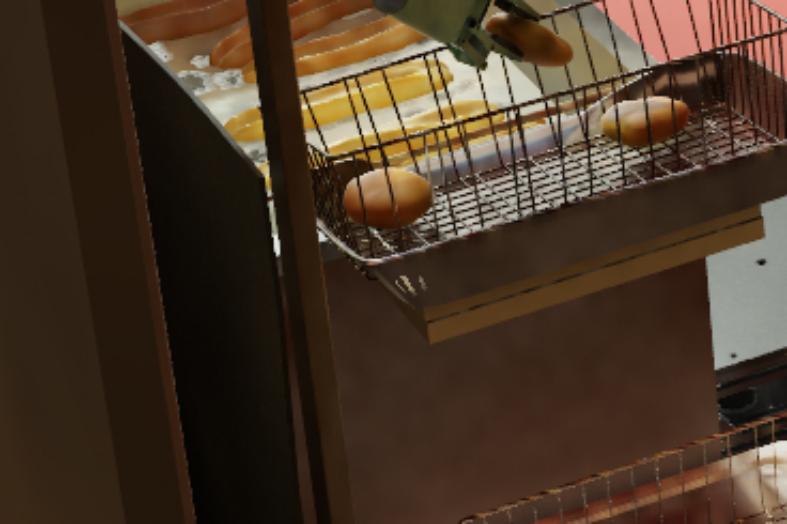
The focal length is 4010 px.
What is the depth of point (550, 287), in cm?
386.4
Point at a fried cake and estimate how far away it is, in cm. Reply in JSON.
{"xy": [507, 26], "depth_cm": 388.7}
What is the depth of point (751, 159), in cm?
383.6
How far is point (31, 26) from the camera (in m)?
3.395
